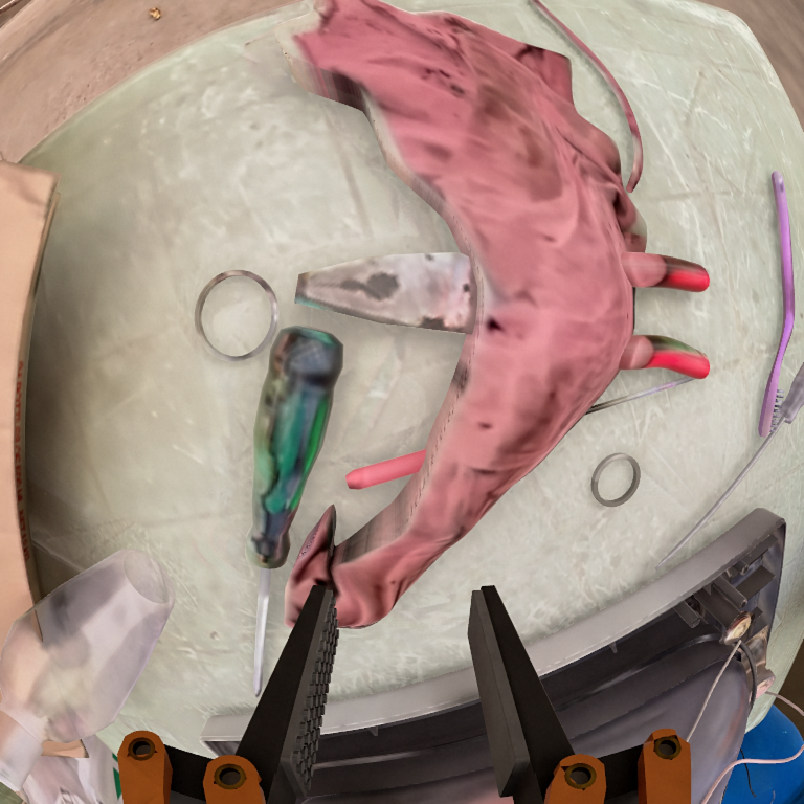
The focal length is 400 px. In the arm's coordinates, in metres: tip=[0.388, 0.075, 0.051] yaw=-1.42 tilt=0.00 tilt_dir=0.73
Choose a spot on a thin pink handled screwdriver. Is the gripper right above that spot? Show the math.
Thin pink handled screwdriver: pixel (410, 461)
Going straight down, the gripper lands at: (403, 543)
Gap right in the picture ≈ 0.004 m
Gap up in the picture ≈ 0.031 m
Picture right, in the arm's axes = (cos(yaw), sin(yaw)) = (cos(-1.42), sin(-1.42)) = (0.150, -0.989)
Picture up, in the arm's axes = (-sin(yaw), cos(yaw)) = (0.989, 0.150)
Move = gap right · picture right + gap up · picture up = 0.004 · (0.150, -0.989) + 0.031 · (0.989, 0.150) = (0.031, 0.001) m
New position = tip + move = (0.388, 0.075) + (0.031, 0.001) = (0.419, 0.076) m
Distance to move = √(0.031² + 0.001²) = 0.031 m
Lined up (within 0.02 m)? 0.031 ≥ 0.02, so no
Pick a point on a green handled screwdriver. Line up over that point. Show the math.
Green handled screwdriver: pixel (292, 443)
Going straight down, the gripper lands at: (403, 543)
Gap right in the picture ≈ -0.045 m
Gap up in the picture ≈ 0.044 m
Picture right, in the arm's axes = (cos(yaw), sin(yaw)) = (cos(-1.42), sin(-1.42)) = (0.150, -0.989)
Picture up, in the arm's axes = (-sin(yaw), cos(yaw)) = (0.989, 0.150)
Move = gap right · picture right + gap up · picture up = -0.045 · (0.150, -0.989) + 0.044 · (0.989, 0.150) = (0.037, 0.051) m
New position = tip + move = (0.388, 0.075) + (0.037, 0.051) = (0.425, 0.126) m
Distance to move = √(0.037² + 0.051²) = 0.063 m
Lined up already (within 0.02 m)? 0.063 ≥ 0.02, so no
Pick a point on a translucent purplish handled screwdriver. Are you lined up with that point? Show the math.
Translucent purplish handled screwdriver: pixel (795, 394)
Going straight down, the gripper lands at: (403, 543)
Gap right in the picture ≈ 0.260 m
Gap up in the picture ≈ 0.064 m
Picture right, in the arm's axes = (cos(yaw), sin(yaw)) = (cos(-1.42), sin(-1.42)) = (0.150, -0.989)
Picture up, in the arm's axes = (-sin(yaw), cos(yaw)) = (0.989, 0.150)
Move = gap right · picture right + gap up · picture up = 0.260 · (0.150, -0.989) + 0.064 · (0.989, 0.150) = (0.102, -0.248) m
New position = tip + move = (0.388, 0.075) + (0.102, -0.248) = (0.490, -0.173) m
Distance to move = √(0.102² + (-0.248)²) = 0.268 m
Lined up (within 0.02 m)? 0.268 ≥ 0.02, so no
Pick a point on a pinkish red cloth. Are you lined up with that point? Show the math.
Pinkish red cloth: pixel (497, 136)
Going straight down, the gripper lands at: (403, 543)
Gap right in the picture ≈ 0.040 m
Gap up in the picture ≈ 0.176 m
Picture right, in the arm's axes = (cos(yaw), sin(yaw)) = (cos(-1.42), sin(-1.42)) = (0.150, -0.989)
Picture up, in the arm's axes = (-sin(yaw), cos(yaw)) = (0.989, 0.150)
Move = gap right · picture right + gap up · picture up = 0.040 · (0.150, -0.989) + 0.176 · (0.989, 0.150) = (0.180, -0.013) m
New position = tip + move = (0.388, 0.075) + (0.180, -0.013) = (0.568, 0.062) m
Distance to move = √(0.180² + (-0.013)²) = 0.180 m
Lined up (within 0.02 m)? 0.180 ≥ 0.02, so no
